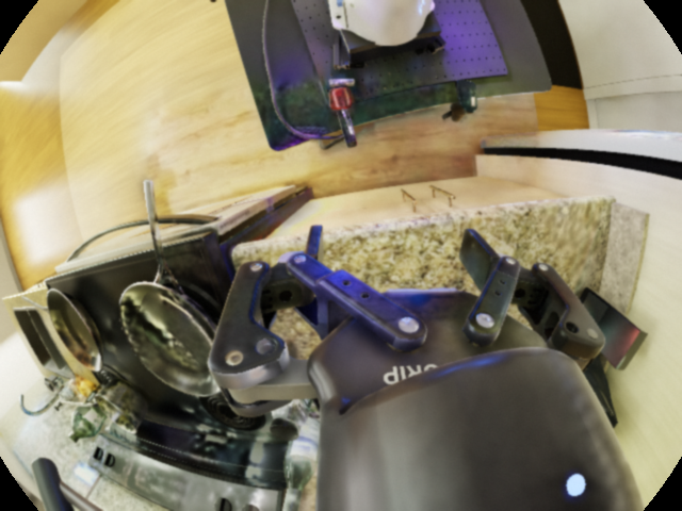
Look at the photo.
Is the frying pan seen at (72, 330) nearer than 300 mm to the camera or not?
no
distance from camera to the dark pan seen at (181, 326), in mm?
about 461 mm
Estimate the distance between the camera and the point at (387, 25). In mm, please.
about 302 mm
